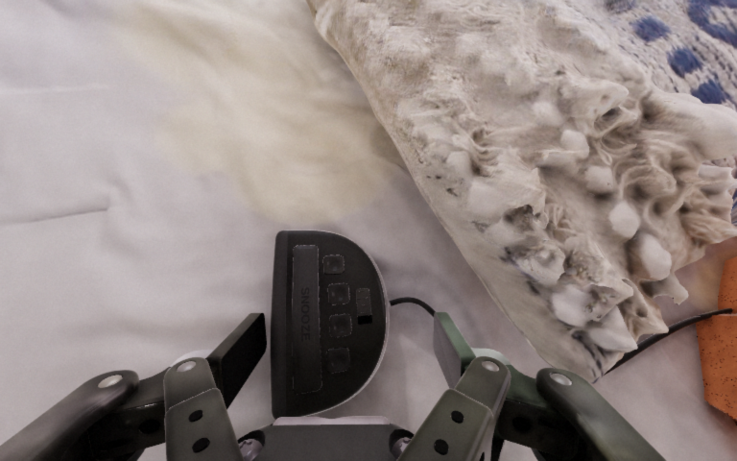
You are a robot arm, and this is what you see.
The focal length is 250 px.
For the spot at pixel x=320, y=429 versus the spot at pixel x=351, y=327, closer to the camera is the spot at pixel x=320, y=429.
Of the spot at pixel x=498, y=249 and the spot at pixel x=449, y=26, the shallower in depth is the spot at pixel x=498, y=249.
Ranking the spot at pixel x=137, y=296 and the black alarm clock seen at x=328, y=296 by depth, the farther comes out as the spot at pixel x=137, y=296.
